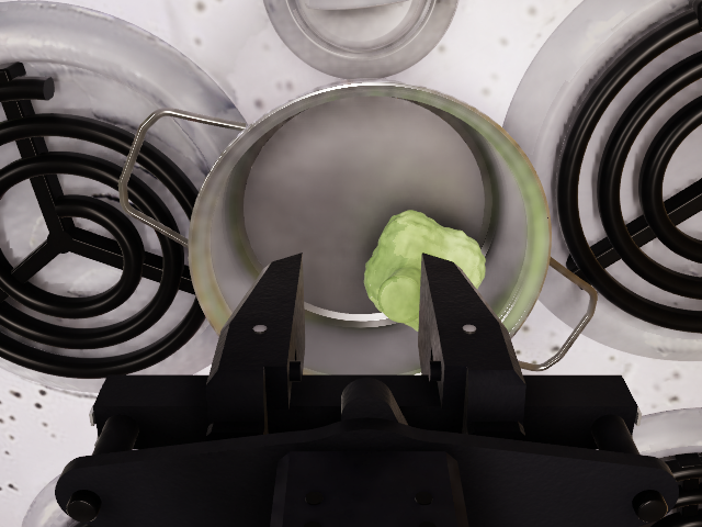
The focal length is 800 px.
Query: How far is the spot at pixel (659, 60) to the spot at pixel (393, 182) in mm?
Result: 83
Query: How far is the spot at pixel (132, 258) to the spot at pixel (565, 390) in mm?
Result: 149
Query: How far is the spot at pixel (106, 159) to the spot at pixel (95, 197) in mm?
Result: 14
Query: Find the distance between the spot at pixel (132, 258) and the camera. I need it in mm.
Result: 250
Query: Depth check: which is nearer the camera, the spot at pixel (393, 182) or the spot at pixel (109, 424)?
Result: spot at pixel (109, 424)
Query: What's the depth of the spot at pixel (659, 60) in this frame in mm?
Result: 226
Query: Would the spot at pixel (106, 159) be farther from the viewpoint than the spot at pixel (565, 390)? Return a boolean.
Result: True
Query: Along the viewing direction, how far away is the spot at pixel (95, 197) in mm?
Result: 256
